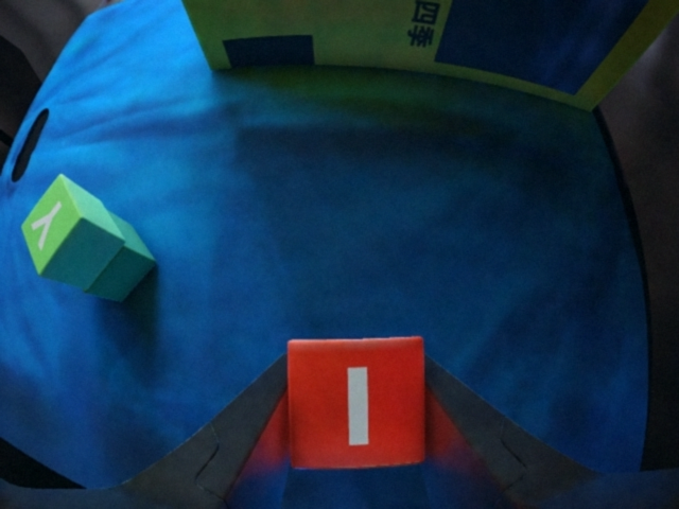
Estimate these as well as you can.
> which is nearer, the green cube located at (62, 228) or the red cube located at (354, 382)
The red cube.
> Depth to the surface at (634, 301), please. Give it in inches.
5.5 inches.
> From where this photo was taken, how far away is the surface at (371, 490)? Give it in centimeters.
11.8 centimeters.
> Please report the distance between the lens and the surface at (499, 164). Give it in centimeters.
15.8 centimeters.
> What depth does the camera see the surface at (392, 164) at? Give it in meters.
0.157 meters.
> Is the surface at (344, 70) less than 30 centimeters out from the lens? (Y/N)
Y.
